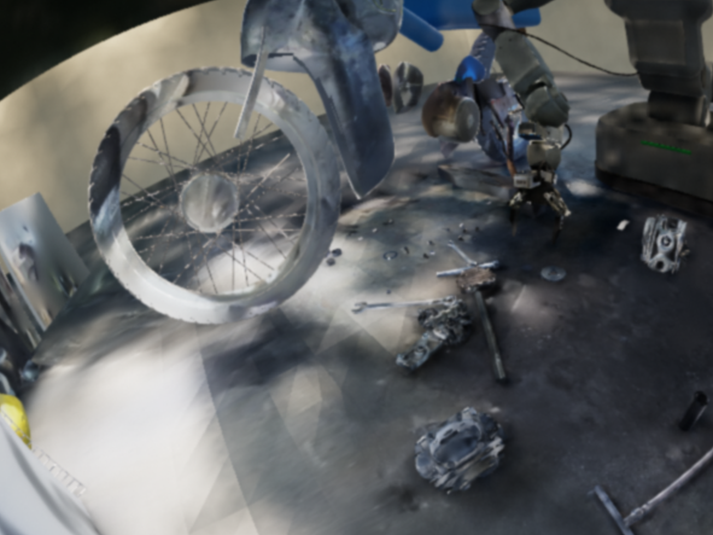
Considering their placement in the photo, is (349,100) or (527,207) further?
(527,207)

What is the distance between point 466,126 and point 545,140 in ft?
0.93

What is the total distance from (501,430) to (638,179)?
2.828 ft

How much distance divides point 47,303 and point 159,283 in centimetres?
99.1

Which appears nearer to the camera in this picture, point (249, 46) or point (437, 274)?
point (249, 46)

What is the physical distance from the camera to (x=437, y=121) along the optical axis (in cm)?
87.3

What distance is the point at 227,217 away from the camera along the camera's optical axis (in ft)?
2.23

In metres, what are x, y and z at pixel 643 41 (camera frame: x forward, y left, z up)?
(0.557, -0.712, 0.567)

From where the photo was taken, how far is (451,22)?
3.068ft

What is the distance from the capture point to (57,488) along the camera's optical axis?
407mm

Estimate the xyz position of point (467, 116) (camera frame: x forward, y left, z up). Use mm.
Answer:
(855, -291, 399)

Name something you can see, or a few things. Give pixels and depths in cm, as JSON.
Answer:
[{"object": "motorcycle", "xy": [358, 91], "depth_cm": 63.3}, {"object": "finned cover", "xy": [474, 283], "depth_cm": 75.8}, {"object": "grey upright panel", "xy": [28, 260], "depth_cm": 106.6}]

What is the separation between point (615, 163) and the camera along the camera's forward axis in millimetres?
845

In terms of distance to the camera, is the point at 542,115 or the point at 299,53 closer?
the point at 299,53

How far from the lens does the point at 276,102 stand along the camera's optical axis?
24.98 inches

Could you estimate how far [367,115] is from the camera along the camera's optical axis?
2.155 ft

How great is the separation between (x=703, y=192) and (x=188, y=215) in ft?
4.12

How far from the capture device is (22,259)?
1.02 meters
